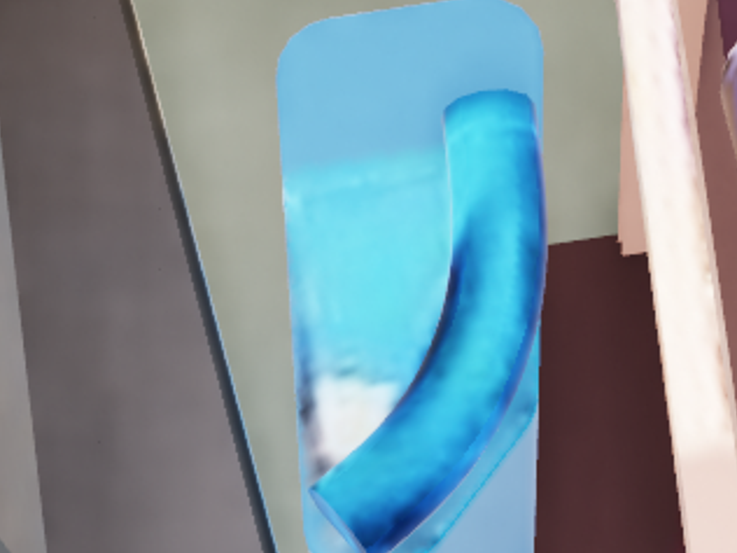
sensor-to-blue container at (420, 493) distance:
62.9 cm
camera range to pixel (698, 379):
55.3 cm
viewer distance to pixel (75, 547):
68.8 cm
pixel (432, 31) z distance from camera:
71.2 cm
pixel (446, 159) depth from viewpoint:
68.3 cm
